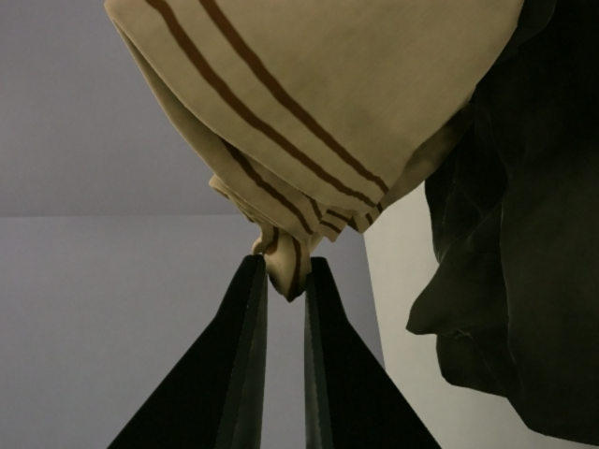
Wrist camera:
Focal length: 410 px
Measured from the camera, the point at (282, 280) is 0.101 metres away.
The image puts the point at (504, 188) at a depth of 0.107 metres.
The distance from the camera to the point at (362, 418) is 0.069 metres.
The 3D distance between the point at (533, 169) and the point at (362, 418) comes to 0.057 metres.
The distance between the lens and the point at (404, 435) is 0.066 metres.
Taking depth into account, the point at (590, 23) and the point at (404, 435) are 0.073 metres apart.
